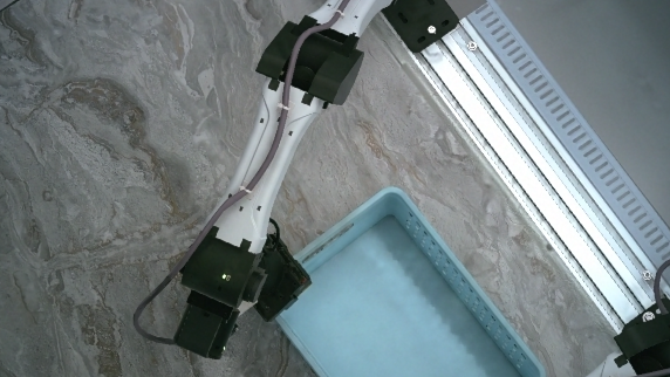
The z-distance from the camera to the spot at x=429, y=289 is 3.03 m.
The spot at x=648, y=343 and the spot at x=526, y=288 are 0.48 m apart.
In camera coordinates, the spot at x=526, y=288 has a depth of 3.03 m.
